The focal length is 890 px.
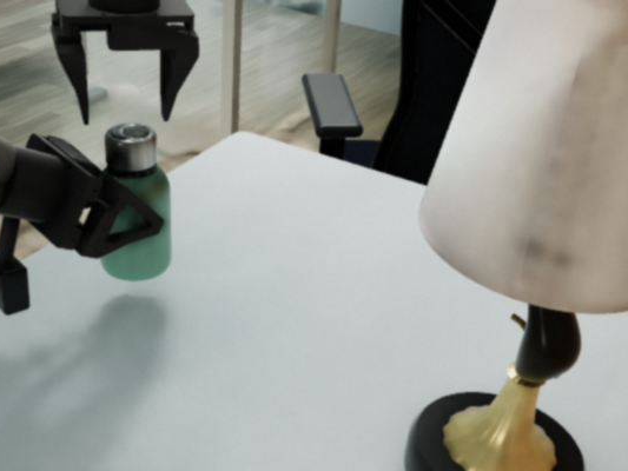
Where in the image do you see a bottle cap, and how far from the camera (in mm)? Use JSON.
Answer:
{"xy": [139, 145], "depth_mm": 763}

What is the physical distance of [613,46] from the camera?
1.486ft

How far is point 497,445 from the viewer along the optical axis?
0.641 meters

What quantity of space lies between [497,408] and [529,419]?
0.079 feet

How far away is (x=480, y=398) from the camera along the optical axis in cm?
71.9

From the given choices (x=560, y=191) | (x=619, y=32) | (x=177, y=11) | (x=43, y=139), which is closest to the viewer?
(x=619, y=32)

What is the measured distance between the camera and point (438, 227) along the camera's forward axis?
0.547 m

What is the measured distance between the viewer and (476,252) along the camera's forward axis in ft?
1.712

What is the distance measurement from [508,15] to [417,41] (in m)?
0.848

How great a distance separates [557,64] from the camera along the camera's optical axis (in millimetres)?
466

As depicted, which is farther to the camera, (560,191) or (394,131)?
(394,131)

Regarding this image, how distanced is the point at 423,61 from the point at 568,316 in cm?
81.2

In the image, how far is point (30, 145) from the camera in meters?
0.769

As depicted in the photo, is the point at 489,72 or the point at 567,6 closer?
the point at 567,6

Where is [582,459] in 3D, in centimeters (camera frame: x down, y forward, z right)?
(16.8, 66.8, 20.1)

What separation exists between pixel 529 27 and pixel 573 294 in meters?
0.151

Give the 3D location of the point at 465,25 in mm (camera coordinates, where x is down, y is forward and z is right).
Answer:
(-296, 1257, 214)

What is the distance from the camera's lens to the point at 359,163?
1.858 metres
